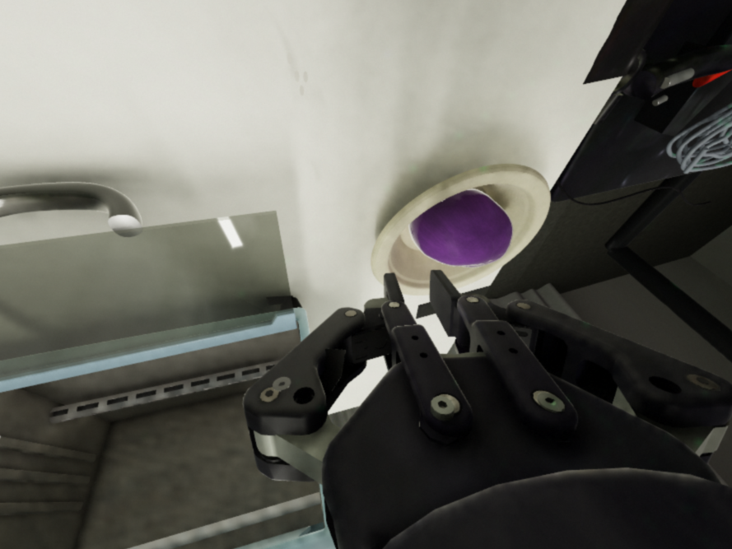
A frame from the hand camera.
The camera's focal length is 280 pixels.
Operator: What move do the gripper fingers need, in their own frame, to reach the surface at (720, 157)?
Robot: About 372 millimetres right, 75 millimetres up and 182 millimetres forward.
